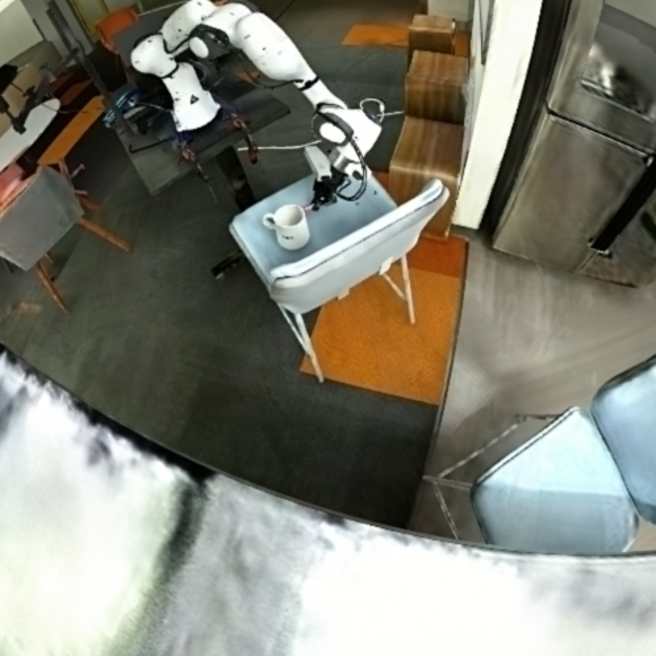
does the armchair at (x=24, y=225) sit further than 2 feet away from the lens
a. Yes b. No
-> a
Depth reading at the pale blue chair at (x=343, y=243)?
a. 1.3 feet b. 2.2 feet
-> b
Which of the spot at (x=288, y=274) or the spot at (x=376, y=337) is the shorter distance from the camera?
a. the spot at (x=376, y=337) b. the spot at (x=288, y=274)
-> b
